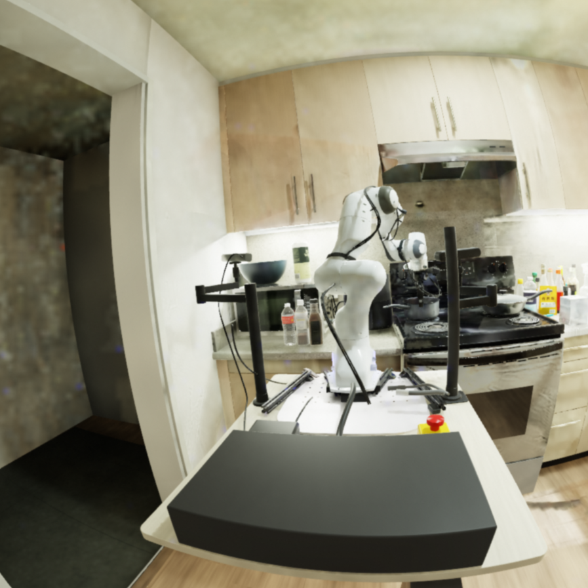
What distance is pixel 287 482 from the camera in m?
0.49

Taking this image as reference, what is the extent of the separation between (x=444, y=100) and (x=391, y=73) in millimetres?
323

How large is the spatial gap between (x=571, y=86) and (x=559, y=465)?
2.24m

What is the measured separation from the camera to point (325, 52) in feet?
4.87

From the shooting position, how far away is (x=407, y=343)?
1.27 meters

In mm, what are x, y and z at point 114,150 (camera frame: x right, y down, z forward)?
(-692, -554, 1078)

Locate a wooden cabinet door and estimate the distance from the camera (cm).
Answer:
(256, 185), 172.8 cm

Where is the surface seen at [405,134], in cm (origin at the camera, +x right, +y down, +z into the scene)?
(58.5, -81.9, 153.1)

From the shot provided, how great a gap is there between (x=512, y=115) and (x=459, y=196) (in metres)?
0.60

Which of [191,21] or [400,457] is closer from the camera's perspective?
[400,457]

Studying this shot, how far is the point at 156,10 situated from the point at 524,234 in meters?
2.30

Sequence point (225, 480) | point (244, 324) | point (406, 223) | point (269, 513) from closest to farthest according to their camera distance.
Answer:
1. point (269, 513)
2. point (225, 480)
3. point (244, 324)
4. point (406, 223)

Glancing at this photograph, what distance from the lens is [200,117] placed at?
1.50 metres

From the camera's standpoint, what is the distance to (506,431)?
1.22 meters

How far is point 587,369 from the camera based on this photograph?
1177 millimetres

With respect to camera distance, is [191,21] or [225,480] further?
[191,21]

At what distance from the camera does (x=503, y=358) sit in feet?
3.70

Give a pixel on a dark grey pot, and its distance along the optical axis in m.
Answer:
[414,313], 1.578 m

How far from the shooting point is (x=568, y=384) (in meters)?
1.24
